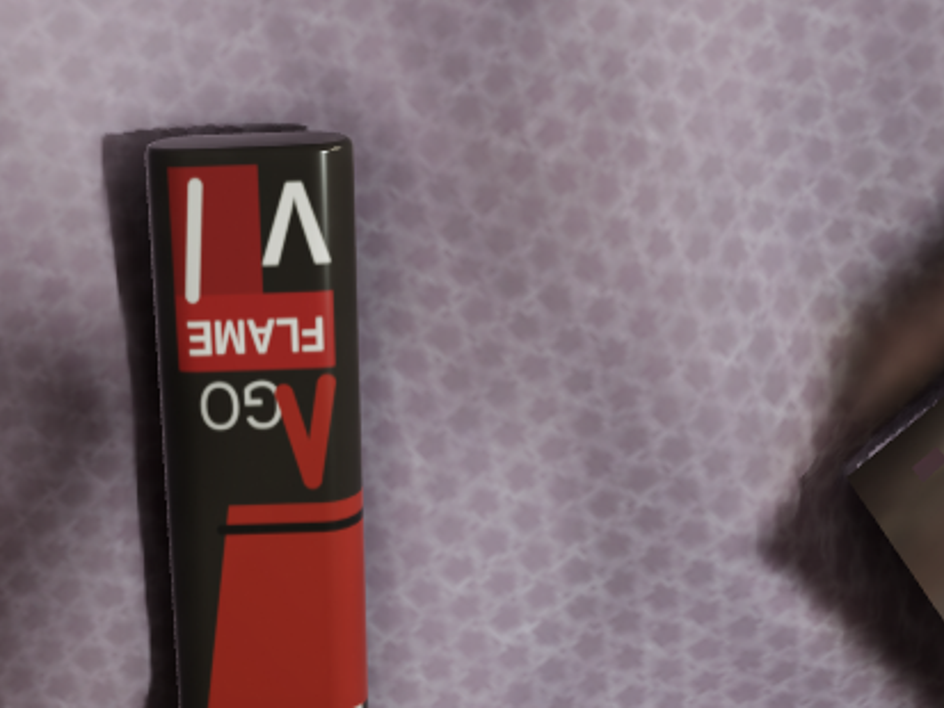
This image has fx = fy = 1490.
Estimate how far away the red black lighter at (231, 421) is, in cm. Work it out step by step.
True size ≈ 2.3 cm
Endpoints: (162, 424), (360, 418)
Apparent size = sqrt((360 - 162)^2 + (424 - 418)^2) = 198 px
Depth = focal length * true size / apparent size = 1490 * 2.3 / 198 = 17.3 cm
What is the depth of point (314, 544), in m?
0.178
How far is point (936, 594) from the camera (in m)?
0.160
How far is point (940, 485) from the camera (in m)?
0.173
